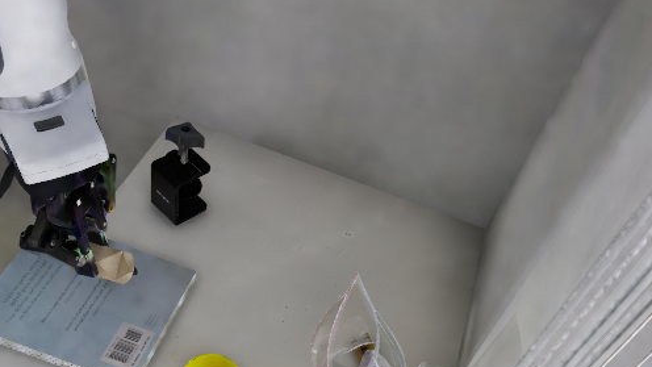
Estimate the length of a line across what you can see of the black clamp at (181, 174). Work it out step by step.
Actual size ≈ 6.2 cm
Opposite edges: (151, 174), (204, 174)
Size in the image = 204 - 151 = 53 px
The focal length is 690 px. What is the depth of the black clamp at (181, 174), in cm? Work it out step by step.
Depth = focal length · actual size / size in the image = 690 · 6.2 / 53 = 80.7 cm
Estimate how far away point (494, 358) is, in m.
0.55
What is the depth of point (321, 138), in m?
0.92
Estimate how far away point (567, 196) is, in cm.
60.0
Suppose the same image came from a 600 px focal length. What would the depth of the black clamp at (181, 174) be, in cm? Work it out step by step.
Depth = focal length · actual size / size in the image = 600 · 6.2 / 53 = 70.2 cm
